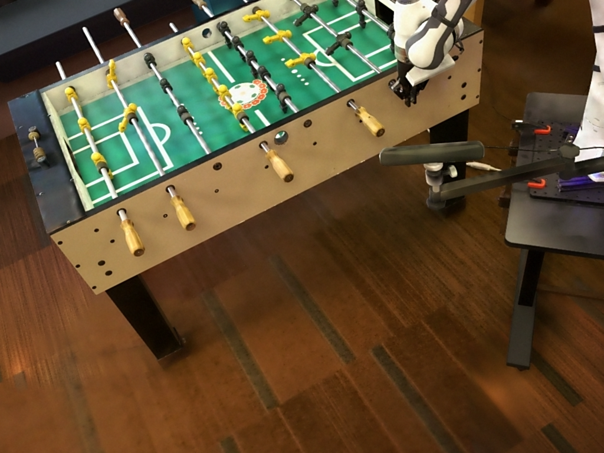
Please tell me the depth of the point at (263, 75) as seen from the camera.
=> about 6.4 ft
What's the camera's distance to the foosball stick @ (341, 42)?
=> about 6.6 ft
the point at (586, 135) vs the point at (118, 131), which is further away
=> the point at (118, 131)
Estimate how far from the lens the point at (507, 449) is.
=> about 6.1 ft
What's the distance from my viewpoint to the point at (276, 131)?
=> about 5.7 ft
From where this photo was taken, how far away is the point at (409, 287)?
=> about 7.6 ft
